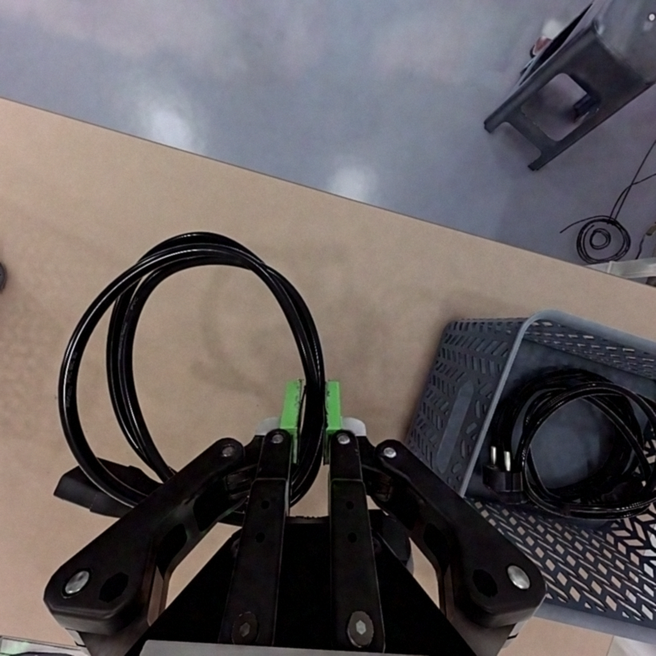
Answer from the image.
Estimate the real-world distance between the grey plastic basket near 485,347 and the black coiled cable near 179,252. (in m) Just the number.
0.234

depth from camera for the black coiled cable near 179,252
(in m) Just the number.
0.135

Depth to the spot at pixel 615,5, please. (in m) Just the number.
0.755

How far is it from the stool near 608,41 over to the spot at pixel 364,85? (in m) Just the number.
0.773

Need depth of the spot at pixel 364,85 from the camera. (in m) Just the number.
1.134

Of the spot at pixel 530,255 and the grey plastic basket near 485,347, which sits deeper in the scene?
spot at pixel 530,255

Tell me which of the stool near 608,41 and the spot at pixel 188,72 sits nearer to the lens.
stool near 608,41

